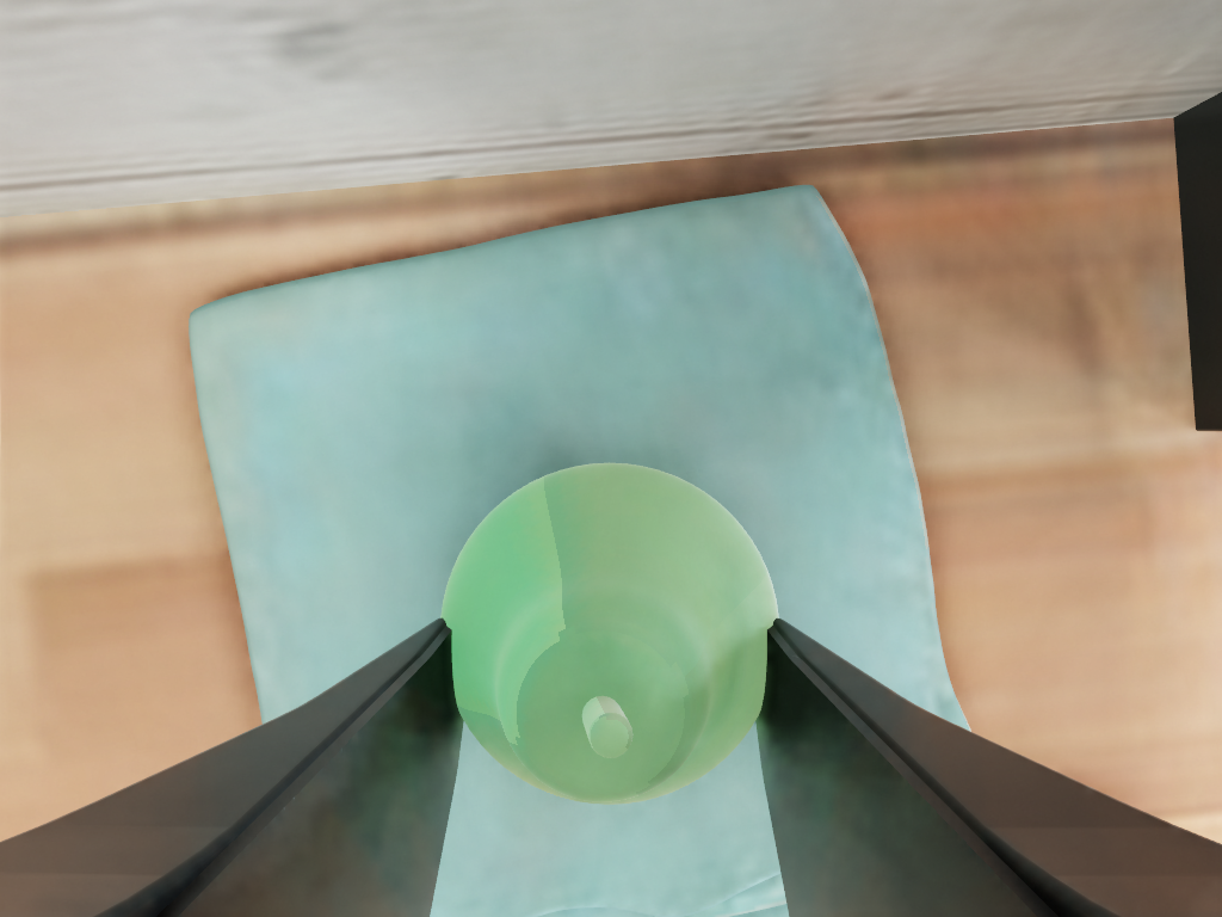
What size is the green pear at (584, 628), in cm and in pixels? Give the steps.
Physical span ≈ 3.7 cm
Edges: (442, 601), (767, 663)
Span in the image = √((767 - 442)² + (663 - 601)²) = 331 px
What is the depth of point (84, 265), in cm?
14.8
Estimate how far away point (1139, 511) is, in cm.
15.1
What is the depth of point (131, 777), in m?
0.15
